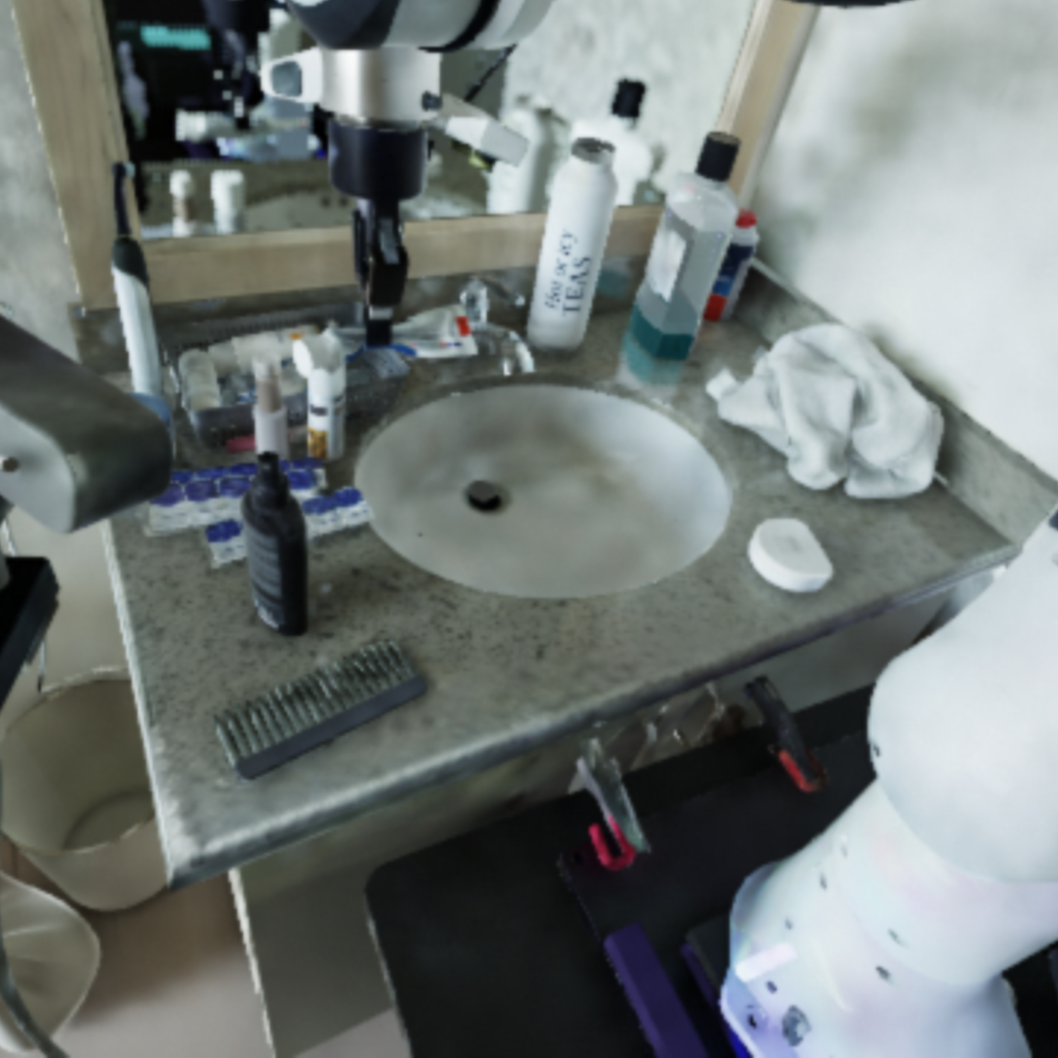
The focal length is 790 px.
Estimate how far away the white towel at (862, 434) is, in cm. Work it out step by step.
Actual span ≈ 22.9 cm
Endpoints: (767, 354), (926, 487)
Span in pixels = √((926 - 767)² + (487 - 354)²) = 207 px
Distance from the camera = focal length × actual span / span in pixels = 790 × 22.9 / 207 = 87.4 cm
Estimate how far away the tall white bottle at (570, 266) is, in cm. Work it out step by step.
Actual span ≈ 25.1 cm
Endpoints: (554, 354), (595, 138)
Span in pixels = √((595 - 554)² + (354 - 138)²) = 220 px
Distance from the camera = focal length × actual span / span in pixels = 790 × 25.1 / 220 = 90.1 cm
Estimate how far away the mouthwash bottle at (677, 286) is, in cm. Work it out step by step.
Actual span ≈ 22.0 cm
Endpoints: (656, 357), (710, 178)
Span in pixels = √((710 - 656)² + (357 - 178)²) = 187 px
Distance from the camera = focal length × actual span / span in pixels = 790 × 22.0 / 187 = 92.9 cm
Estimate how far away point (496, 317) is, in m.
1.04
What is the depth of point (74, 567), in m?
1.02
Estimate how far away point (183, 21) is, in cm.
68.7
